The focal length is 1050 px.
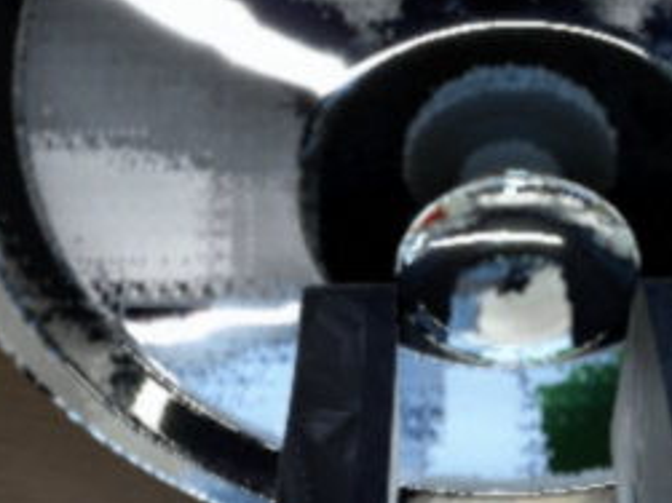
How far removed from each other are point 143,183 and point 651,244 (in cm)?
4.3

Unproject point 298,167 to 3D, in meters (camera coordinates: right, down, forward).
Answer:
(-0.003, -0.007, 0.084)

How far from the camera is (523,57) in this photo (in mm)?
76

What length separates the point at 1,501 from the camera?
0.399ft

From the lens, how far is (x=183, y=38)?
0.262ft

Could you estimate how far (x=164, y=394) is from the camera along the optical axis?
10.6 centimetres

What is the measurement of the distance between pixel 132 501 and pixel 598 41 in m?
0.07

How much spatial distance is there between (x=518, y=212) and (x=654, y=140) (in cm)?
1.5

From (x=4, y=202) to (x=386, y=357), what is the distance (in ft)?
0.12

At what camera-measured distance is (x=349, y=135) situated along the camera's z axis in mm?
82

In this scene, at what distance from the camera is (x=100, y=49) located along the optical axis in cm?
8.2

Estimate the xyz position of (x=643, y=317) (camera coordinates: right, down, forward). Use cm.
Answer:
(2.4, 0.5, 7.8)

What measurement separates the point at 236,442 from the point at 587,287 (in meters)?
0.05

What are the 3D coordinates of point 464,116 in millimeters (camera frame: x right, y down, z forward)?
(10, -10, 80)

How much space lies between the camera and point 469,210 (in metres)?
0.07

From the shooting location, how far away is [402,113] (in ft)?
0.26

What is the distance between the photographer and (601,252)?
75mm
